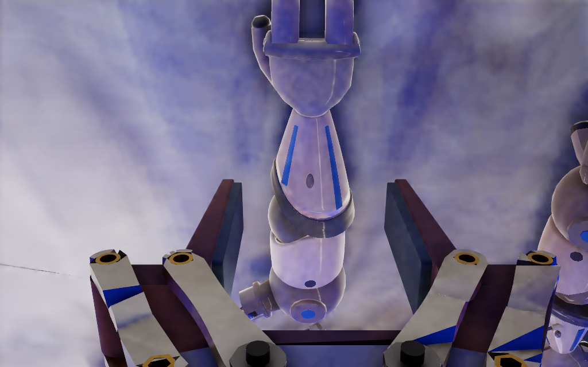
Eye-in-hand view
Is the camera more than 6in away from pixel (118, 134)?
Options: Yes | No
Yes
Is the camera more than 14in away from pixel (240, 22)?
Options: Yes | No
No
Is the camera more than 3in away from pixel (281, 61)?
Options: Yes | No
Yes
Is the camera more than 4in away from pixel (123, 106)?
Options: No | Yes
Yes
Is the camera more than 19in away from pixel (510, 61)?
Options: Yes | No
No
Is the camera more than 4in away from pixel (559, 292)?
Options: Yes | No
Yes
